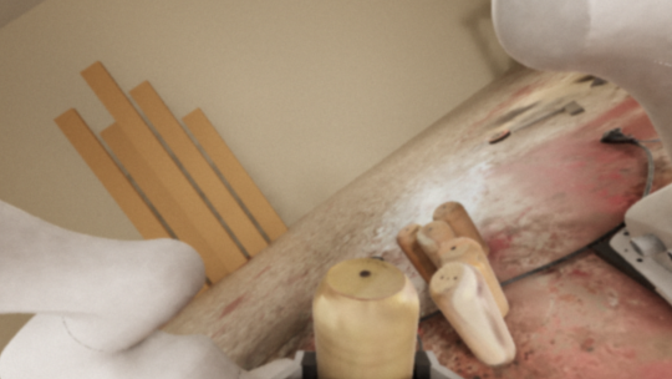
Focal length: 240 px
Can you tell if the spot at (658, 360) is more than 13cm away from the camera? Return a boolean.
true
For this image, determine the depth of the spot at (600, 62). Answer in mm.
159mm
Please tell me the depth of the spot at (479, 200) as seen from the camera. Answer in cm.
68.0cm
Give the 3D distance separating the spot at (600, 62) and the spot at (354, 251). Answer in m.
0.860m
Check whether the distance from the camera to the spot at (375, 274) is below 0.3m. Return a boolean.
true
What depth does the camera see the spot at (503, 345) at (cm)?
28.5cm
